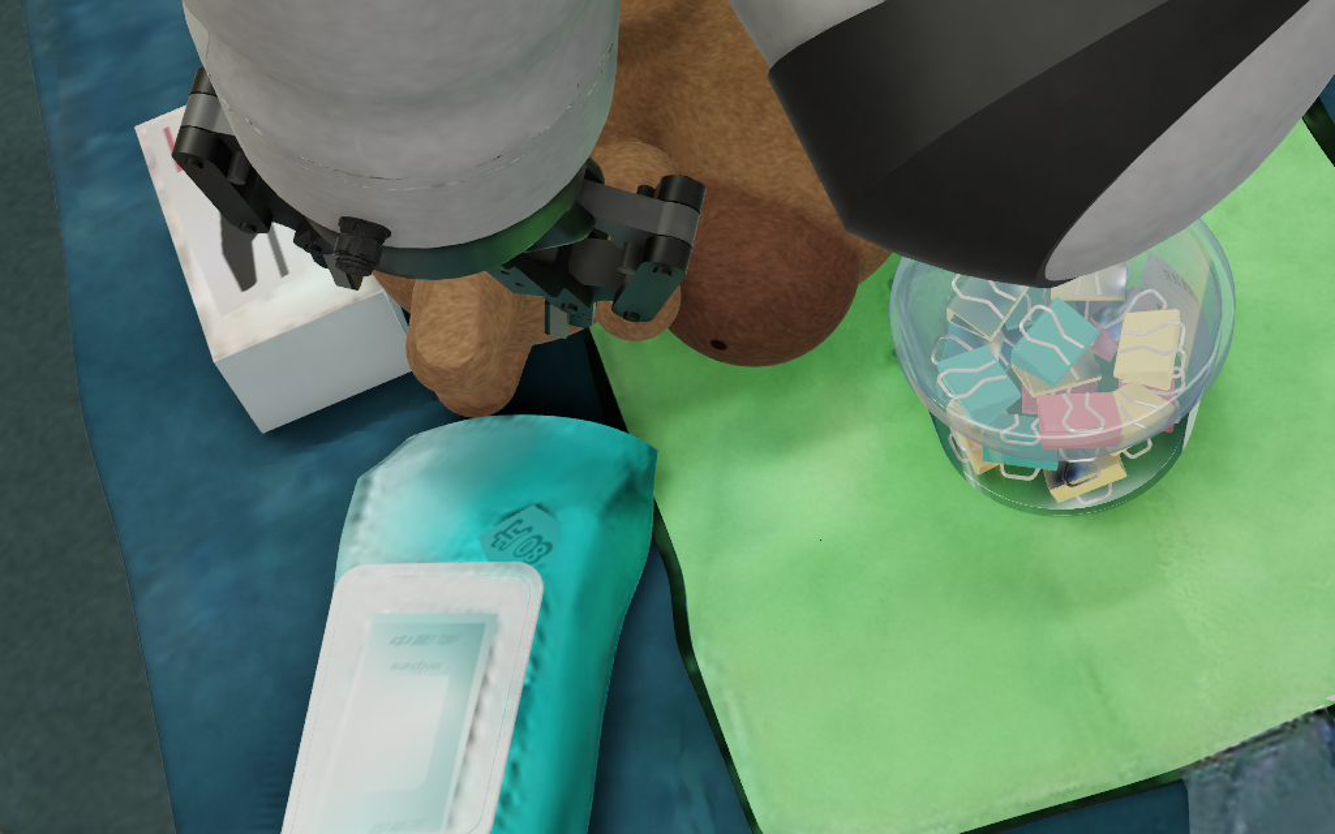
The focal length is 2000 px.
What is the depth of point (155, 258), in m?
0.83
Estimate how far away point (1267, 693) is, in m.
0.64
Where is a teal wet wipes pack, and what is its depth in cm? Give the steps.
Position in the image: (447, 567)
Opposite edges: (329, 605), (612, 663)
Size in the image = √((612 - 329)² + (663 - 605)²) = 289 px
Physical size ≈ 9.8 cm
Distance from the camera = focal length × physical size / size in the image = 2000 × 9.8 / 289 = 67.8 cm
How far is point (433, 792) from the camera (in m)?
0.64
